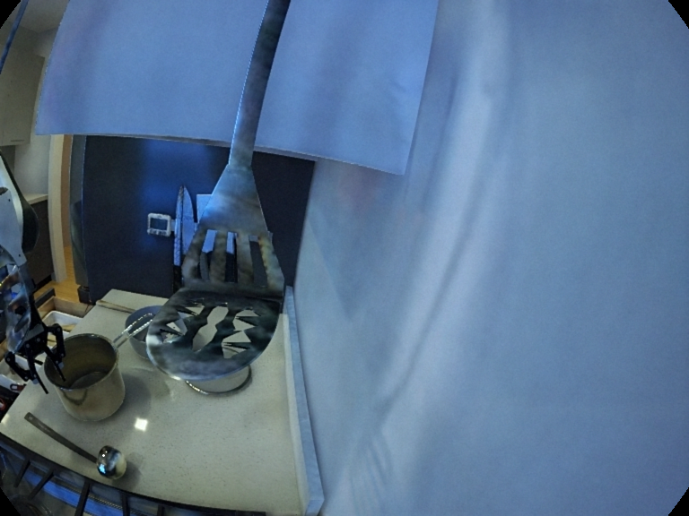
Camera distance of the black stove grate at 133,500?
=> 21.5 centimeters
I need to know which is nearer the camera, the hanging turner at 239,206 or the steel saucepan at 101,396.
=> The hanging turner
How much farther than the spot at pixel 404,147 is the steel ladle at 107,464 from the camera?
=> 3.5 centimeters
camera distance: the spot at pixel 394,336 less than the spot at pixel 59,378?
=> Yep
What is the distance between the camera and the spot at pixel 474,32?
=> 12.7 centimeters
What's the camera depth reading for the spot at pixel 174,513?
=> 22.7 centimeters
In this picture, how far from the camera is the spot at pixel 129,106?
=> 14.7 centimeters
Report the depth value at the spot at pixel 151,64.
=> 14.0 centimeters
